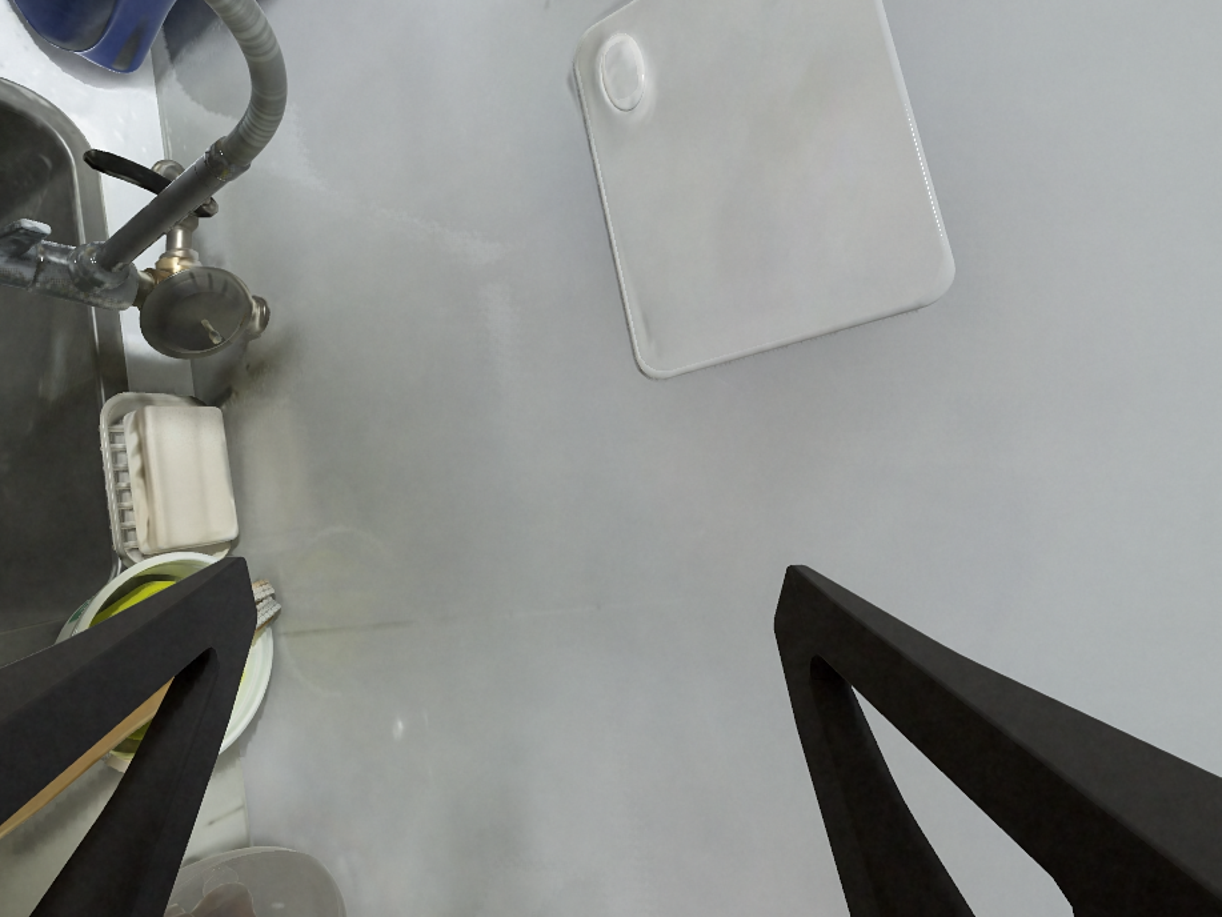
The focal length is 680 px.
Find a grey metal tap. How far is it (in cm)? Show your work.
Position in the image: (175, 292)
Edges: (37, 260), (259, 334)
Apparent size = sqrt((259 - 37)**2 + (334 - 260)**2) = 234 px
Real size ~ 13.9 cm
Depth = focal length * real size / apparent size = 680 * 13.9 / 234 = 40.4 cm
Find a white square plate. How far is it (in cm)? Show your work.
Position in the image: (828, 187)
Edges: (598, 179), (907, 94)
Apparent size = sqrt((907 - 598)**2 + (179 - 94)**2) = 320 px
Real size ~ 13.3 cm
Depth = focal length * real size / apparent size = 680 * 13.3 / 320 = 28.3 cm
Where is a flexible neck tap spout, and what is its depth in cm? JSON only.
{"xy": [265, 112], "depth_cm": 28.0}
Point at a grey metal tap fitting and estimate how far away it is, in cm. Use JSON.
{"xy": [1, 263], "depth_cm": 35.0}
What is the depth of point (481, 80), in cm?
37.9
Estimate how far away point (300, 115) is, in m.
0.462
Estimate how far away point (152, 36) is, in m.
0.526
